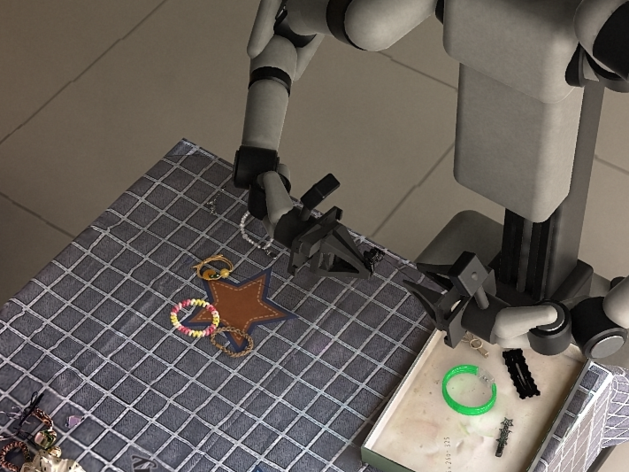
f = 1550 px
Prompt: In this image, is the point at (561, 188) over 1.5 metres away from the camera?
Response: Yes

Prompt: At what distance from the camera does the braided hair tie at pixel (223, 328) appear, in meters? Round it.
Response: 2.2 metres

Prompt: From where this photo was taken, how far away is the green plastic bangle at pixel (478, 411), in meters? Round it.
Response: 2.1 metres

